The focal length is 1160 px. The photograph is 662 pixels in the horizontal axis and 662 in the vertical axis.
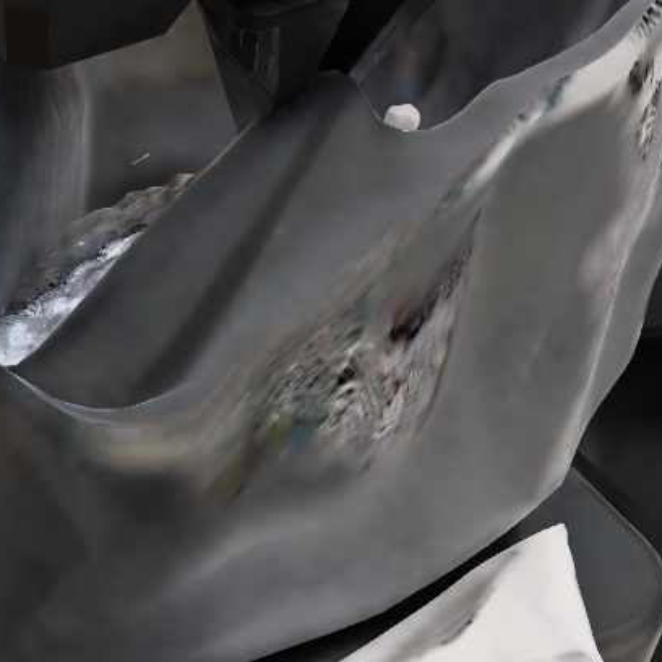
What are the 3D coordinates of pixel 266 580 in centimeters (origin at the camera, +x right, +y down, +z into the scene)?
(-1.6, 6.2, 28.8)

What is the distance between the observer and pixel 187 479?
9.50 inches

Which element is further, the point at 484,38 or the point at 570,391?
the point at 484,38

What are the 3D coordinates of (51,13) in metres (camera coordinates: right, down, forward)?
(-0.049, -0.056, 0.203)

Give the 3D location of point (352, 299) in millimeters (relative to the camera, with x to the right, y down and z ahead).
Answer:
(5, -7, 248)

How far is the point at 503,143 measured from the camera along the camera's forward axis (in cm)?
25.9

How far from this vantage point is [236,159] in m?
0.291

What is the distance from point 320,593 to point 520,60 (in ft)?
0.636

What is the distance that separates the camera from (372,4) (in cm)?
28.4

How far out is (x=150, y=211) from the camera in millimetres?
369

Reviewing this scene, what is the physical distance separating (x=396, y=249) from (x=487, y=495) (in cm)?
10.2

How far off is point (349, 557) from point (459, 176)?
0.106 m

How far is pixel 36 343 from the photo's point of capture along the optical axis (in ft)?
1.118

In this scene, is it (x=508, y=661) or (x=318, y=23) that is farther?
(x=508, y=661)

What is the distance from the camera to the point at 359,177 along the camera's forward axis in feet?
0.905

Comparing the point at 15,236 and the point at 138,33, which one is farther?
the point at 15,236

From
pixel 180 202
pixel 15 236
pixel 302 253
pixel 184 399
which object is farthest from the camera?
pixel 15 236

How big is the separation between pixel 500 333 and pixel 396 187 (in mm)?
51

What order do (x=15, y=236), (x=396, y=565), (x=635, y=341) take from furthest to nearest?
(x=635, y=341)
(x=15, y=236)
(x=396, y=565)

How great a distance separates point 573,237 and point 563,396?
5.5 cm

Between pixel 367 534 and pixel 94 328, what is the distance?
87mm

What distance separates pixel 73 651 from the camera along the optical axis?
0.284 meters

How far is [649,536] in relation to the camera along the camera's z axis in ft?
1.219
